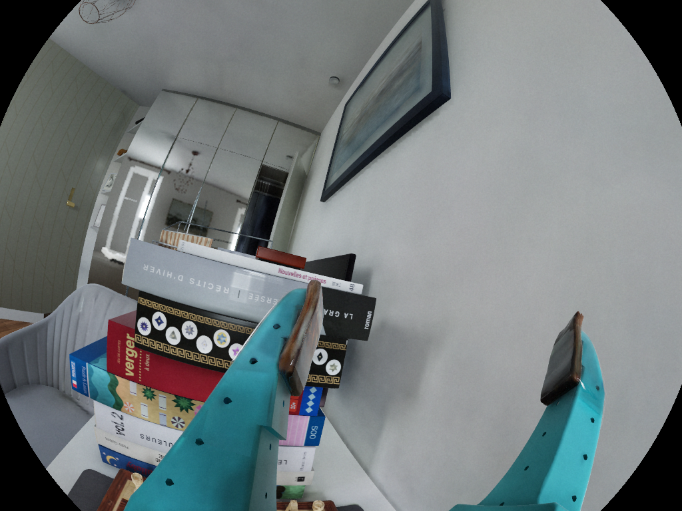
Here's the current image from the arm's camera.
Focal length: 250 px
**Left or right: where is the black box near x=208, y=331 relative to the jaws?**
Looks like left.

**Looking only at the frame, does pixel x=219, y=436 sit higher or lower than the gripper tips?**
In the frame, pixel x=219, y=436 appears lower than the gripper tips.

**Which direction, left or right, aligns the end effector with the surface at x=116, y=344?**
Left, I think.

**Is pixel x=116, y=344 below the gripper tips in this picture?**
Yes.

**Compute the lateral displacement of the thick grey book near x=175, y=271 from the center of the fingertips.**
Close to 14.9 cm left.

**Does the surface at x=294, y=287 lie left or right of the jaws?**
Pretty sure it's left.

